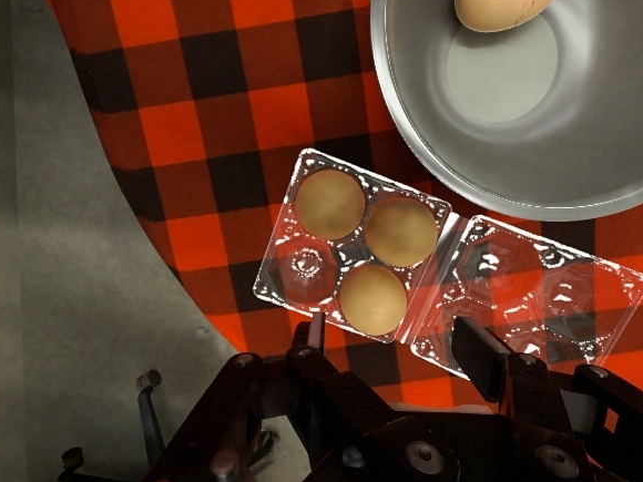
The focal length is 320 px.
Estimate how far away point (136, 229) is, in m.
1.001
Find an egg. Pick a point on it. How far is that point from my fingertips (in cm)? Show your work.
Where the fingertips would meet: at (386, 327), depth ≈ 16.5 cm
Egg: at (381, 306), depth ≈ 18.6 cm
Ahead = object depth − fingertip depth = 18.6 − 16.5 = 2.1 cm
Right of the fingertips ≈ 0.2 cm
Down from the fingertips ≈ -0.7 cm
Straight-line distance = √(ahead² + right² + down²) = √(2.1² + 0.2² + (-0.7)²) = 2.2 cm
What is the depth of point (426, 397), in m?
0.270
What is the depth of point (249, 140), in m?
0.232
